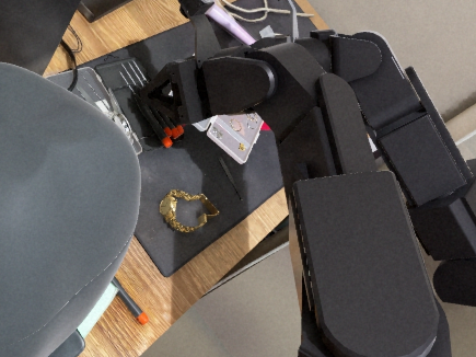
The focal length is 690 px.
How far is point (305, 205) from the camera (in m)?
0.540
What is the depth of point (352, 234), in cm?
51.5
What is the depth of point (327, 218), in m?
0.528
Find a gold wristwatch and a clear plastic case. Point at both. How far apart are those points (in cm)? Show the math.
Gold wristwatch: pixel (171, 205), depth ~ 77.7 cm
Clear plastic case: pixel (225, 144), depth ~ 90.9 cm
Gap in the image plane ~ 11.2 cm
Depth gap = 90.9 - 77.7 = 13.2 cm
Straight-line distance = sqrt(gap in the image plane**2 + depth gap**2) = sqrt(11.2**2 + 13.2**2) = 17.3 cm
